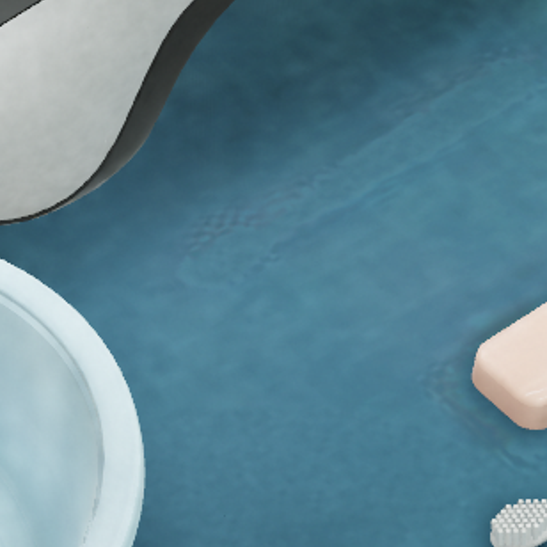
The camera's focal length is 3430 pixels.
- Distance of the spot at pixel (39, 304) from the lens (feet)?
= 4.4
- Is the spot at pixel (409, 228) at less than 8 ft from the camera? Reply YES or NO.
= YES
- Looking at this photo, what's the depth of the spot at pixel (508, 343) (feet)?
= 4.6
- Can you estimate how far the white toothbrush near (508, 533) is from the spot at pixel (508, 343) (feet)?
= 0.3
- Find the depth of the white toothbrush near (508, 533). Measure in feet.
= 4.4
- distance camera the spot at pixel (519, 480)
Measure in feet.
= 4.5
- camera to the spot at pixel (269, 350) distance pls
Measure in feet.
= 4.7
